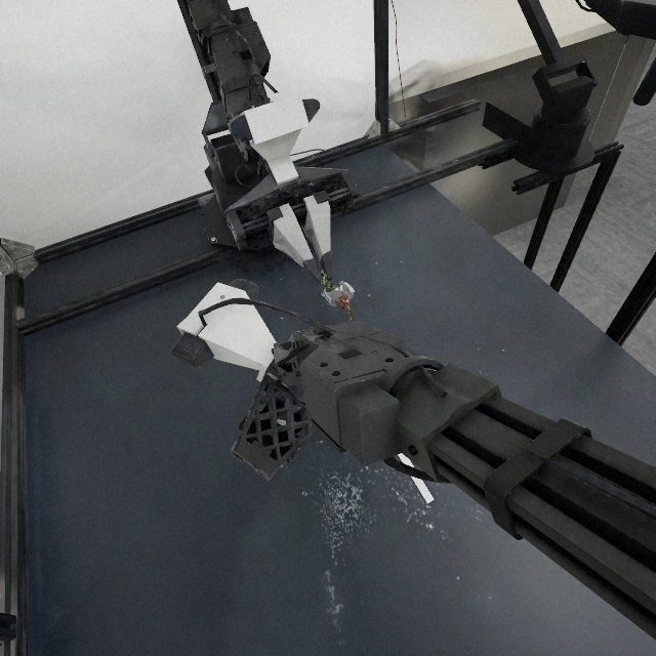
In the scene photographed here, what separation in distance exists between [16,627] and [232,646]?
20.7 cm

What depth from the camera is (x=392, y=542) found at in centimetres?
45.5

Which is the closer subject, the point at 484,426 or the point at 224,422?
the point at 484,426

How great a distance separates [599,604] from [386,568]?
0.19 m

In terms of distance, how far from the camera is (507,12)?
1.33 m

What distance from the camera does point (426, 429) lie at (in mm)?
192

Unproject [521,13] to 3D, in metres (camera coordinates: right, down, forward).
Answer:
(0.572, -0.929, 1.315)

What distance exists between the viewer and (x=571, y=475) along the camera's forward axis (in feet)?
0.48

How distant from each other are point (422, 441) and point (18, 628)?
47.2cm

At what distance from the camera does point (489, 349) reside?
592 mm

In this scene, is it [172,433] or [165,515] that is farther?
[172,433]

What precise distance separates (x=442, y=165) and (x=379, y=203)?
14.5cm

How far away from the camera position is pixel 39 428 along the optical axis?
0.58m

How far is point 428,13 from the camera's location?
54.68 inches

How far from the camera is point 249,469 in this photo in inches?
20.42

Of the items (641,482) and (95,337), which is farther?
(95,337)

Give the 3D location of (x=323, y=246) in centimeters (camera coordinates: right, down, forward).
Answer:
(-0.5, -9.1, 49.4)
